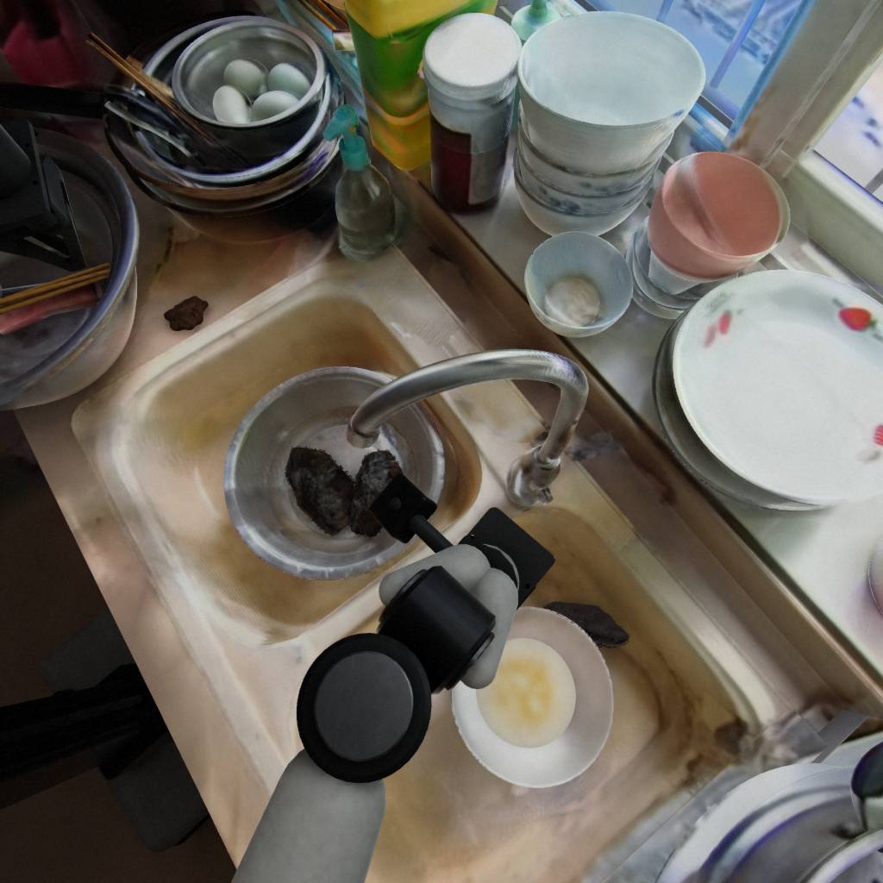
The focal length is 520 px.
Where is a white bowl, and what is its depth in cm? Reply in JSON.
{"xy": [610, 83], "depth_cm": 51.7}
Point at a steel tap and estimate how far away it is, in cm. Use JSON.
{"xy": [523, 486], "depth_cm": 53.3}
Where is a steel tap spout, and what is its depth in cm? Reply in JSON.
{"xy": [433, 374], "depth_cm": 31.0}
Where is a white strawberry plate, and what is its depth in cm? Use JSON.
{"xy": [811, 351], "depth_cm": 46.9}
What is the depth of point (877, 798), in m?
0.316
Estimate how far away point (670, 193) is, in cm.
50.0
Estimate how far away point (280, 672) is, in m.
0.519
